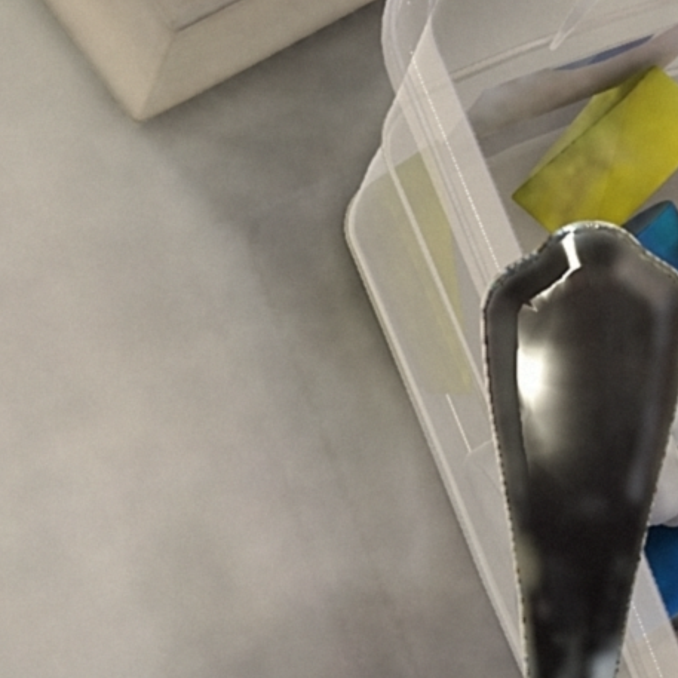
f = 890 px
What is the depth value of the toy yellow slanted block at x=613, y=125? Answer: 25.5 centimeters
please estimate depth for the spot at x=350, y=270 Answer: 25.7 centimeters
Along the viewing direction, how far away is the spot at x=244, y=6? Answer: 19.3 centimeters
